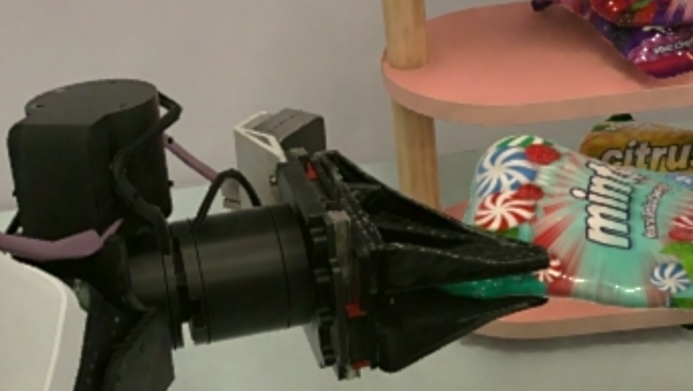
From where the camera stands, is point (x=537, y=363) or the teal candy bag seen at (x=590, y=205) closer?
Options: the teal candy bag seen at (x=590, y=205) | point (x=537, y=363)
the teal candy bag seen at (x=590, y=205)
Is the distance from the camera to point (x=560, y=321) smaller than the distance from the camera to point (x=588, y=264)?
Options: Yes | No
No
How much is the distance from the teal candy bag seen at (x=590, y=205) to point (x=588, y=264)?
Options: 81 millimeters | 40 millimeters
40 millimeters
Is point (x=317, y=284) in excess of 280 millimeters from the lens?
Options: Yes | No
Yes
